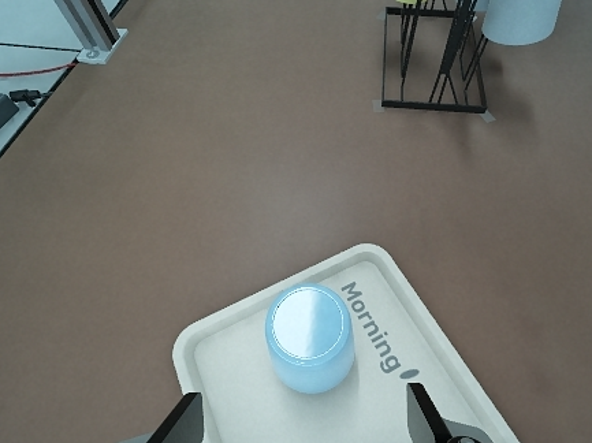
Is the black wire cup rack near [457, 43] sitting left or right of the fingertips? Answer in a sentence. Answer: To line up with the black wire cup rack near [457, 43], the gripper must shift right.
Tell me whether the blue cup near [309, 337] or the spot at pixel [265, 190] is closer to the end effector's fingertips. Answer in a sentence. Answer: Of the blue cup near [309, 337] and the spot at pixel [265, 190], the one closer to the gripper's fingertips is the blue cup near [309, 337].
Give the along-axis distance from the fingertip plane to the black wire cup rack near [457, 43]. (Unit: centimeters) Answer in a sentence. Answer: Along the gripper's pointing direction, the black wire cup rack near [457, 43] lies ahead of the fingertips by 23.4 centimeters.
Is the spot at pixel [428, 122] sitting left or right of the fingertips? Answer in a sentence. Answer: Compared with the jaws, the spot at pixel [428, 122] is off to the right.
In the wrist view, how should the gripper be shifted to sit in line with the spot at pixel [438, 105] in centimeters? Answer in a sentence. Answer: Lining up the fingers on the spot at pixel [438, 105] means moving them 15.4 centimeters to the right and 22.6 centimeters up.
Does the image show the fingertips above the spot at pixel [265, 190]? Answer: No.
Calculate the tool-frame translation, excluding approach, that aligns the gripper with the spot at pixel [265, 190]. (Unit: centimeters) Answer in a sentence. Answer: To line the gripper up with the spot at pixel [265, 190] in its own frame, it should move 6.0 centimeters to the left and 11.2 centimeters up.
